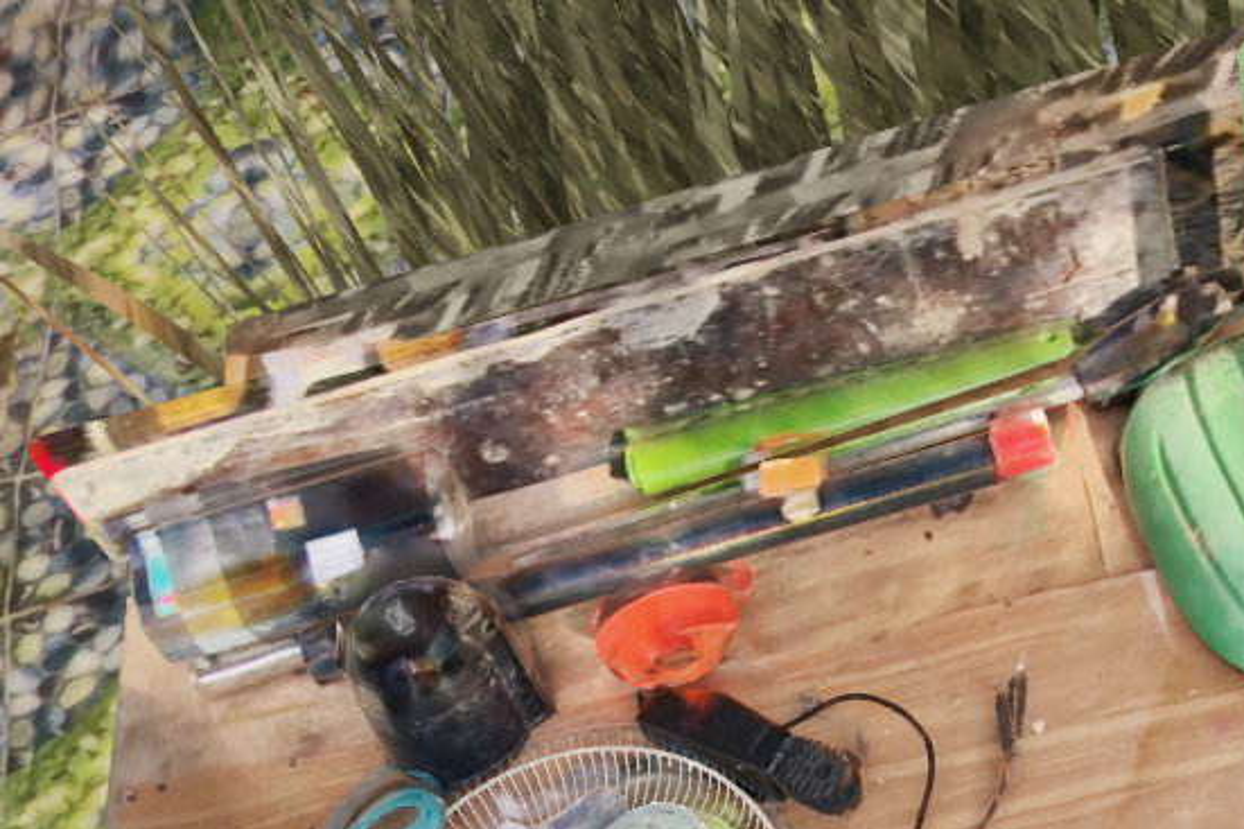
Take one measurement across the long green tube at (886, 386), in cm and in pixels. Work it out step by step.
Real span ≈ 39.5 cm
Edges: (612, 478), (1064, 327)
Apparent span = sqrt((1064 - 612)^2 + (478 - 327)^2) = 477 px
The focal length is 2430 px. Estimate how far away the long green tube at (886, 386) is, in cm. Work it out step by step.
Depth = focal length * real span / apparent span = 2430 * 39.5 / 477 = 201.2 cm
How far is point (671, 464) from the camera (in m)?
2.013
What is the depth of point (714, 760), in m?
1.843
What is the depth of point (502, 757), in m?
1.923
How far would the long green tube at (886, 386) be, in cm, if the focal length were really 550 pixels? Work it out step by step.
Depth = focal length * real span / apparent span = 550 * 39.5 / 477 = 45.5 cm
